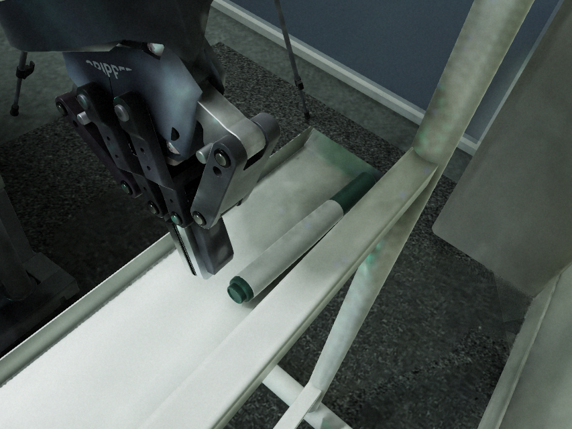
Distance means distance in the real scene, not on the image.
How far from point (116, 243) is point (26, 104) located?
532mm

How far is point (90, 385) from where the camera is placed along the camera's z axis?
24.2cm

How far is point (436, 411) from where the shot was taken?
915 millimetres

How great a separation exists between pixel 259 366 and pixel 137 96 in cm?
13.4

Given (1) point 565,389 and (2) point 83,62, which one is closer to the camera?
(2) point 83,62

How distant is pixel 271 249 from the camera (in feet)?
0.940

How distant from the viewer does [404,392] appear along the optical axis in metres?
0.933

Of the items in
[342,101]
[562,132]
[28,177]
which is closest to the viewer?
[562,132]

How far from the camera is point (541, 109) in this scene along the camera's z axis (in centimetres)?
85.5

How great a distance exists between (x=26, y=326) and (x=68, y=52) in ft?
2.785

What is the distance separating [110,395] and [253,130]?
6.13 inches

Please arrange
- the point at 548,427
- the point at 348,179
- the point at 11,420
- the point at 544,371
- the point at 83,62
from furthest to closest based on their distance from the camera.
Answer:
the point at 544,371 > the point at 548,427 > the point at 348,179 > the point at 11,420 > the point at 83,62

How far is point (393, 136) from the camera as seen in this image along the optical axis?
4.732ft

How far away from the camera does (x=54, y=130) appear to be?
1.270 meters

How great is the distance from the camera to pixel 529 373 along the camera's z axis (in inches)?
32.62

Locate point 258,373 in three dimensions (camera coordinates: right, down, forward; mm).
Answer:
(-13, 76, 229)

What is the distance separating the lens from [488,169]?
3.279 feet

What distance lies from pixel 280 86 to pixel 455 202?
70.8cm

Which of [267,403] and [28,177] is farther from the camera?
[28,177]

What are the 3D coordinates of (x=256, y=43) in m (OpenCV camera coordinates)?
(-0.100, -0.600, 1.666)

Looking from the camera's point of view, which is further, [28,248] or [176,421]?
[28,248]

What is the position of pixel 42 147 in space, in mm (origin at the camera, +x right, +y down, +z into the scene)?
(-598, -167, 1228)

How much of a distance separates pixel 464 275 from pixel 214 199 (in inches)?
42.01
